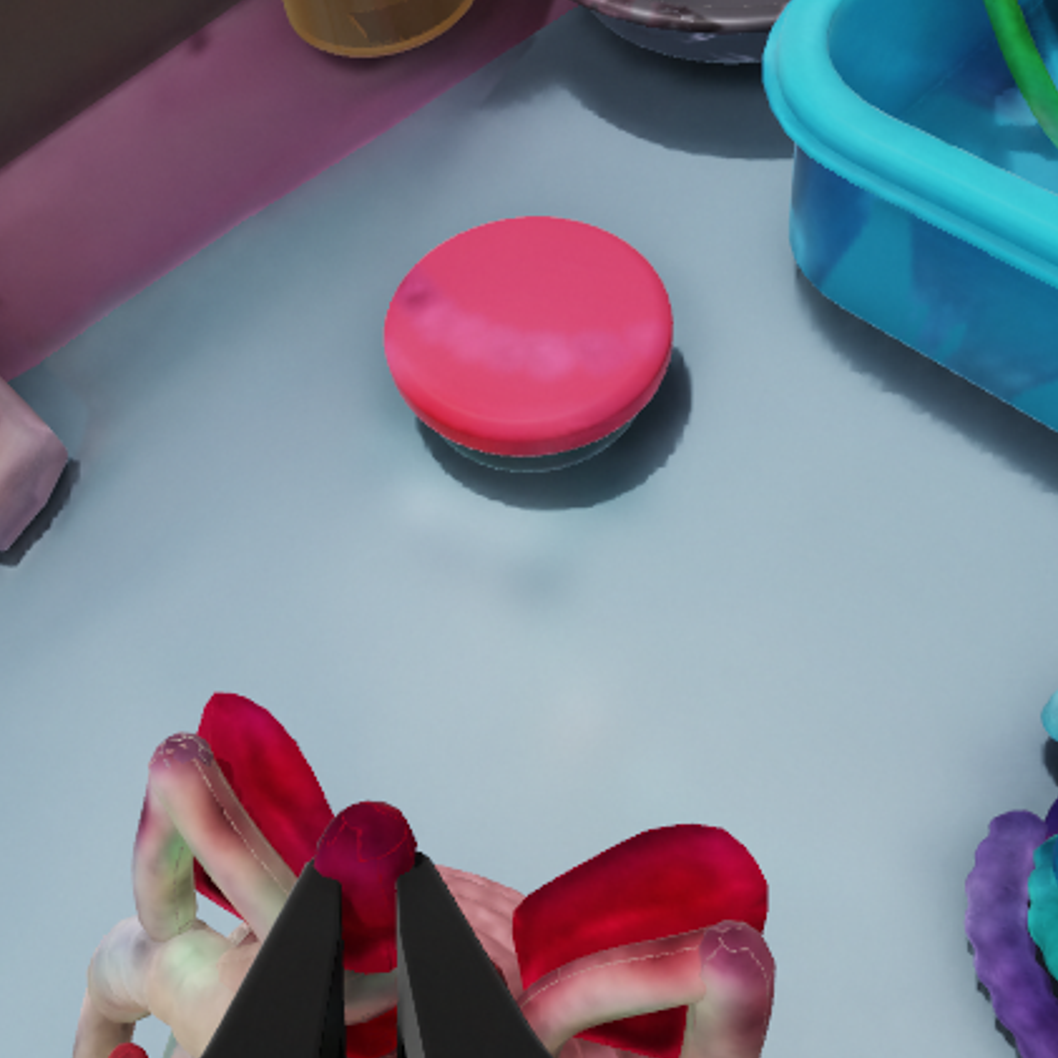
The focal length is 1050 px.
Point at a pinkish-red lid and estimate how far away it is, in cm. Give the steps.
Position in the image: (521, 348)
Endpoints: (384, 336), (673, 336)
Apparent size = 673 - 384 = 289 px
Real size ≈ 7.0 cm
Depth = focal length × real size / apparent size = 1050 × 7.0 / 289 = 25.4 cm
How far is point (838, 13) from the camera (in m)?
0.241
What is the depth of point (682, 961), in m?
0.095
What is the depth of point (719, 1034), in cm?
9.6
